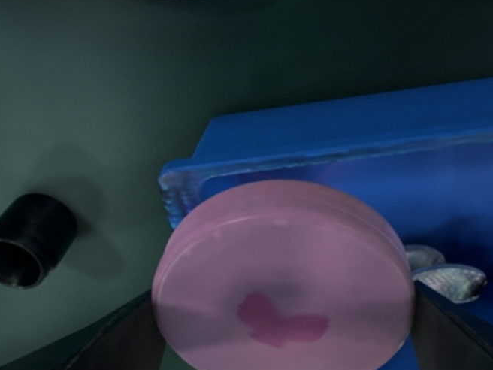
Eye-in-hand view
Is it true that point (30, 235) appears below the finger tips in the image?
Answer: No.
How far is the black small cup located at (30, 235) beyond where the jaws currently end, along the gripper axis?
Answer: 6.4 centimeters from the fingertips.
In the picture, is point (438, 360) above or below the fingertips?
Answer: In the picture, point (438, 360) is below the fingertips.
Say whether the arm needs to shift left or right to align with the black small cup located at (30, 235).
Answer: Left for the black small cup located at (30, 235).
